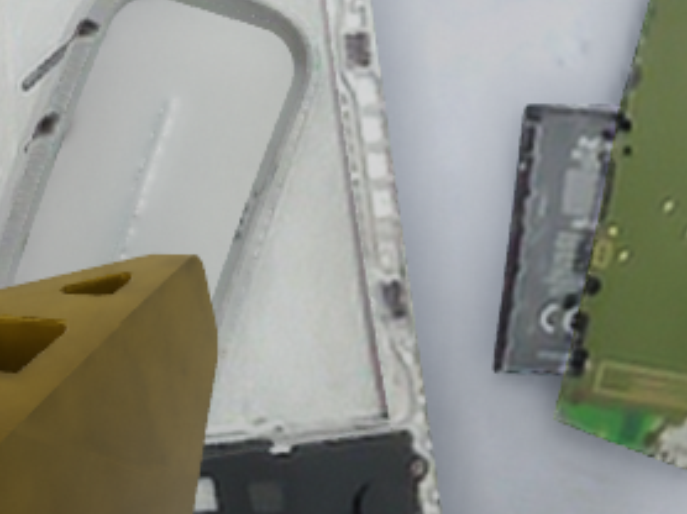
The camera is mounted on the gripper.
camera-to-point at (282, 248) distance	0.15 m
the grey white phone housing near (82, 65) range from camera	0.16 m
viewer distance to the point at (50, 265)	0.16 m
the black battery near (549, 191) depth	0.15 m
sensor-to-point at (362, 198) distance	0.15 m
